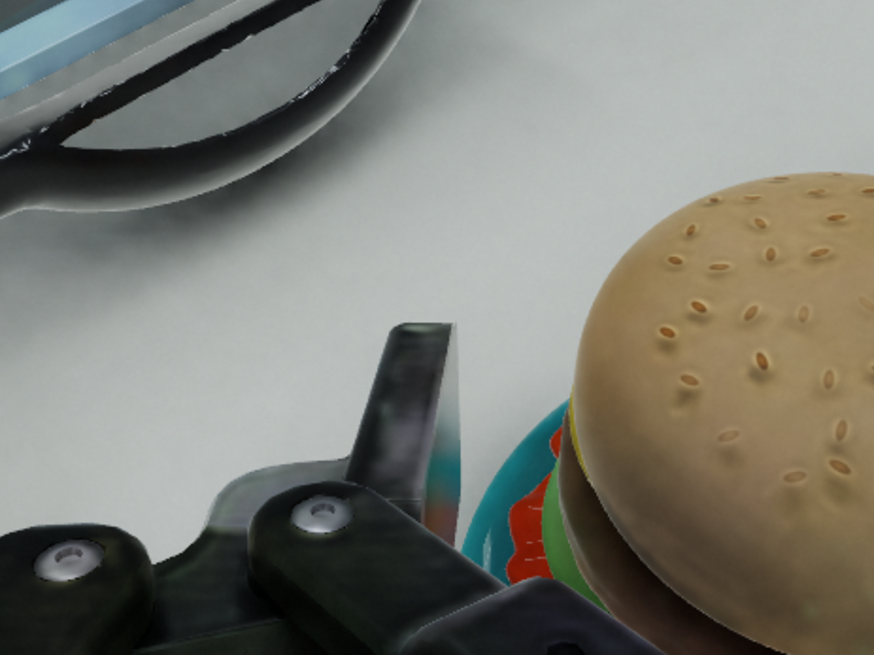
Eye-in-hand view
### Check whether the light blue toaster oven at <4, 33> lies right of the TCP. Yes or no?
No.

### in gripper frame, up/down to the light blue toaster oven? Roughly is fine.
2 centimetres up.

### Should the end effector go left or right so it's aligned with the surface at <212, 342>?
Left.

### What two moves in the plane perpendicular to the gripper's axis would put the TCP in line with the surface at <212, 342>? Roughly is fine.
9 centimetres left / 3 centimetres down.

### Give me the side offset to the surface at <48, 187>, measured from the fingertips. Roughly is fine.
12 centimetres left.

